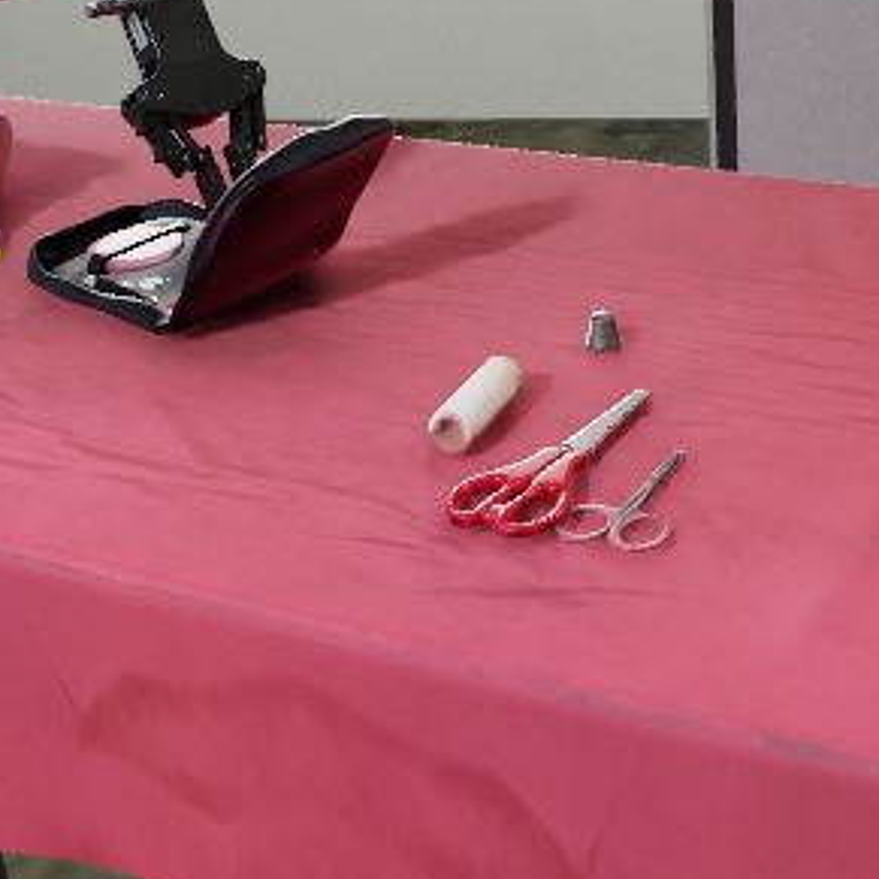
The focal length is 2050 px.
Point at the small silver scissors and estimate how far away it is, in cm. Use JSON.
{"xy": [660, 478], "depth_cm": 90.6}
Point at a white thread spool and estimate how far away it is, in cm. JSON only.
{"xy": [505, 382], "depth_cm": 97.6}
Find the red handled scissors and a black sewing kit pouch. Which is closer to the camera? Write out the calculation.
Red handled scissors: pixel (557, 466), depth ≈ 91.7 cm
Black sewing kit pouch: pixel (110, 261), depth ≈ 118.5 cm
Depths: 91.7 < 118.5
Closer to the camera: red handled scissors
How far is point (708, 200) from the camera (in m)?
1.191
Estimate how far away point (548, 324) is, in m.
1.068
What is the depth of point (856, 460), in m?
0.909
